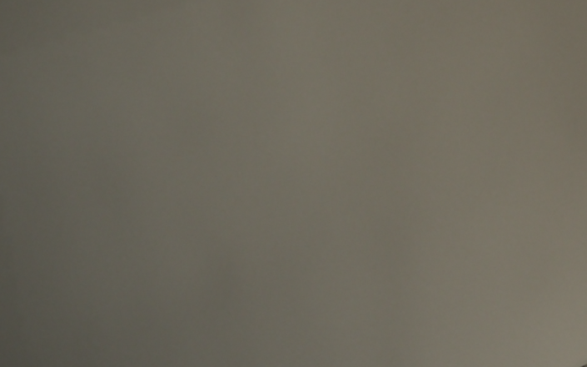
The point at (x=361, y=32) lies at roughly 9 ft from the camera.
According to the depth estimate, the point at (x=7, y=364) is 9 ft from the camera.
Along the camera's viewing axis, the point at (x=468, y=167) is 10 ft out.
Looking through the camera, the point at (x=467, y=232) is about 11 ft away.
